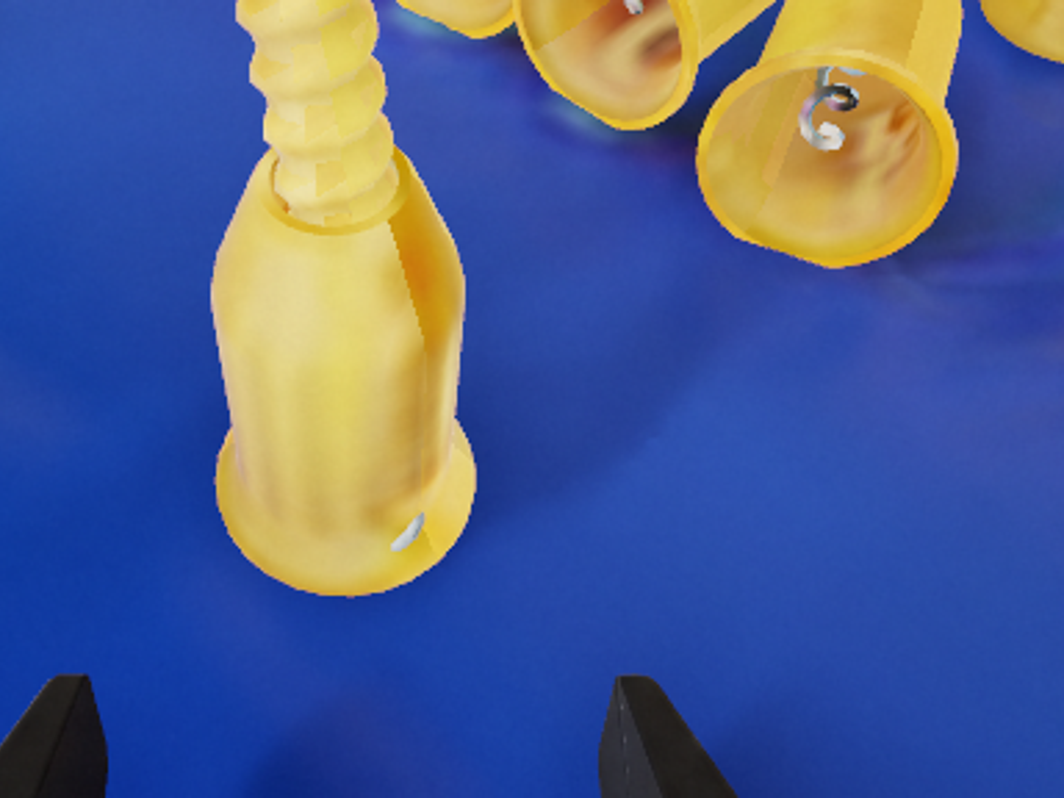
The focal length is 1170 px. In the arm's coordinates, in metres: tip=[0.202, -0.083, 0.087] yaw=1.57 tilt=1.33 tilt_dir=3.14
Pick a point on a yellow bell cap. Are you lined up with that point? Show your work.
Yellow bell cap: pixel (353, 372)
Where the gripper would land, going straight down: (356, 794)
Offset right in the image ≈ 0.000 m
Offset up in the image ≈ 0.028 m
Image right, in the arm's axes = (cos(yaw), sin(yaw)) = (cos(1.57), sin(1.57)) = (0.001, 1.000)
Image up, in the arm's axes = (-sin(yaw), cos(yaw)) = (-1.000, 0.001)
Move = offset right × image right + offset up × image up = 0.000 × (0.001, 1.000) + 0.028 × (-1.000, 0.001) = (-0.028, 0.000) m
New position = tip + move = (0.202, -0.083) + (-0.028, 0.000) = (0.174, -0.083) m
Length of the move = √((-0.028)² + 0.000²) = 0.028 m
Lined up (within 0.02 m)? 0.028 ≥ 0.02, so no
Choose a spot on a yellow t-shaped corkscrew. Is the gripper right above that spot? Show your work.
Yellow t-shaped corkscrew: pixel (344, 175)
Where the gripper would land, going straight down: (356, 794)
Offset right in the image ≈ 0.000 m
Offset up in the image ≈ 0.036 m
Image right, in the arm's axes = (cos(yaw), sin(yaw)) = (cos(1.57), sin(1.57)) = (0.001, 1.000)
Image up, in the arm's axes = (-sin(yaw), cos(yaw)) = (-1.000, 0.001)
Move = offset right × image right + offset up × image up = 0.000 × (0.001, 1.000) + 0.036 × (-1.000, 0.001) = (-0.036, 0.000) m
New position = tip + move = (0.202, -0.083) + (-0.036, 0.000) = (0.166, -0.083) m
Length of the move = √((-0.036)² + 0.000²) = 0.036 m
Lined up (within 0.02 m)? 0.036 ≥ 0.02, so no
